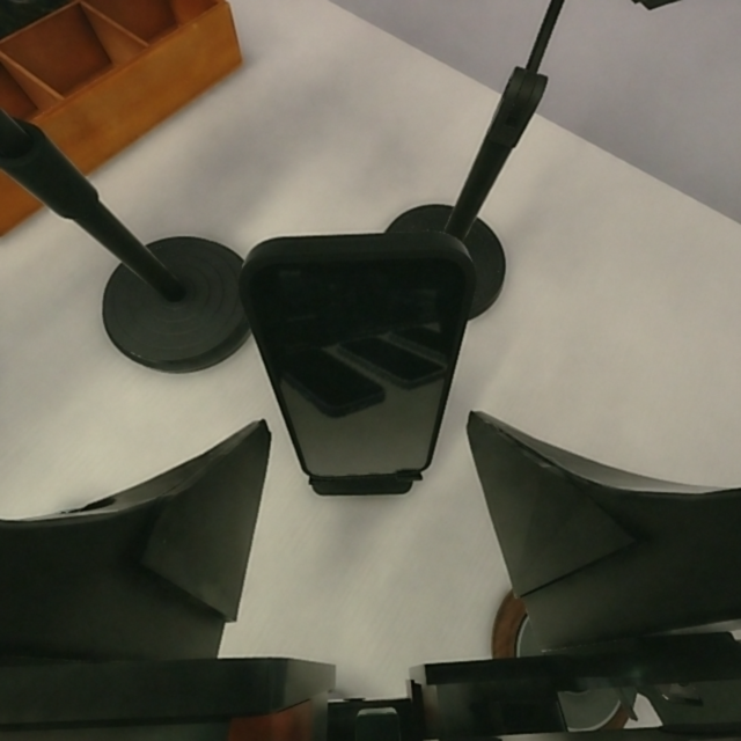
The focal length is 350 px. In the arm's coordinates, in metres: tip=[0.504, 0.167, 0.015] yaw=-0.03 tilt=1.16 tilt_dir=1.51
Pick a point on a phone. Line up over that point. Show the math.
Phone: pixel (338, 361)
Spot straight below the gripper: (362, 422)
Offset right in the image: about -0.011 m
Offset up in the image: about 0.018 m
Image right, in the arm's axes = (cos(yaw), sin(yaw)) = (cos(-0.03), sin(-0.03)) = (1.000, -0.030)
Image up, in the arm's axes = (-sin(yaw), cos(yaw)) = (0.030, 1.000)
Move = offset right * image right + offset up * image up = -0.011 * (1.000, -0.030) + 0.018 * (0.030, 1.000) = (-0.010, 0.018) m
Goal = tip + move = (0.504, 0.167) + (-0.010, 0.018) = (0.494, 0.185) m
Distance to move = sqrt((-0.010)^2 + 0.018^2) = 0.021 m
Lined up to begin with (within 0.02 m)? 0.021 >= 0.02, so no
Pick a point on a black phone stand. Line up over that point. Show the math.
Black phone stand: pixel (483, 247)
Spot straight below the gripper: (362, 422)
Offset right in the image: about 0.114 m
Offset up in the image: about 0.158 m
Image right, in the arm's axes = (cos(yaw), sin(yaw)) = (cos(-0.03), sin(-0.03)) = (1.000, -0.030)
Image up, in the arm's axes = (-sin(yaw), cos(yaw)) = (0.030, 1.000)
Move = offset right * image right + offset up * image up = 0.114 * (1.000, -0.030) + 0.158 * (0.030, 1.000) = (0.119, 0.155) m
Goal = tip + move = (0.504, 0.167) + (0.119, 0.155) = (0.623, 0.322) m
Distance to move = sqrt(0.119^2 + 0.155^2) = 0.195 m
Lined up to begin with (within 0.02 m)? 0.195 >= 0.02, so no
